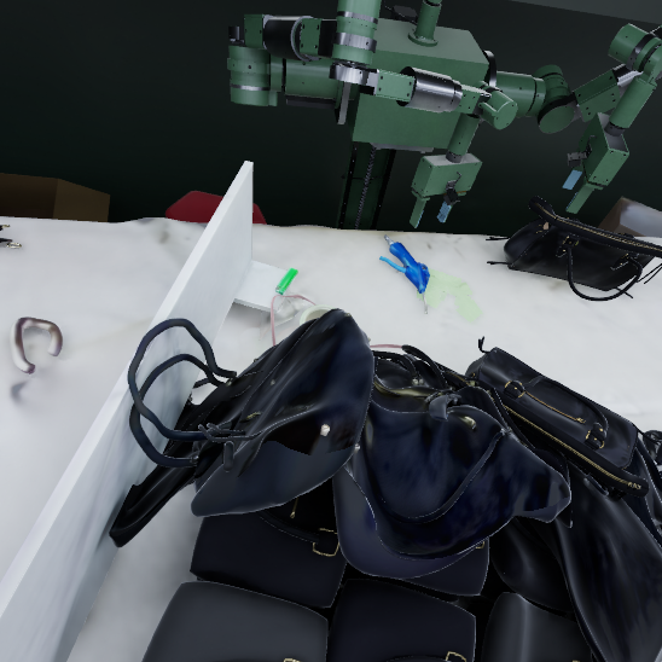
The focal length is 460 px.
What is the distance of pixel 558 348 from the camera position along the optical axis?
1124mm

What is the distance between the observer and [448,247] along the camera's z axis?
1296 mm

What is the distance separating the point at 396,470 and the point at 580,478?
1.277 ft

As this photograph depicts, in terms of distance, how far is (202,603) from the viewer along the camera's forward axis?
0.50 m

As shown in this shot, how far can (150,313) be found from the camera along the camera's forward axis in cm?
102.5

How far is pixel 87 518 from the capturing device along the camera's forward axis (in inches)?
21.22

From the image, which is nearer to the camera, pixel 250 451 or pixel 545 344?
pixel 250 451

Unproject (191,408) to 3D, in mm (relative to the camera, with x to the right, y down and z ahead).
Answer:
(-253, 143, 835)

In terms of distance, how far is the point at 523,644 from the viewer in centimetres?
57.9

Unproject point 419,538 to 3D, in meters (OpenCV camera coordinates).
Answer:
(0.102, 0.237, 0.505)

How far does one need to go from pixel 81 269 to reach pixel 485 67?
1002 mm

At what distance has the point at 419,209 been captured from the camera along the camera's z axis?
3.511 ft

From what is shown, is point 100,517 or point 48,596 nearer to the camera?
point 48,596

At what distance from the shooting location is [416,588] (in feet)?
2.05

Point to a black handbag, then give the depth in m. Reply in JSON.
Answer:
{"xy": [522, 387], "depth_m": 0.810}

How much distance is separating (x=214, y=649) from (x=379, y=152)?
1363 mm

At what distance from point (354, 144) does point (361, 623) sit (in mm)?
1255
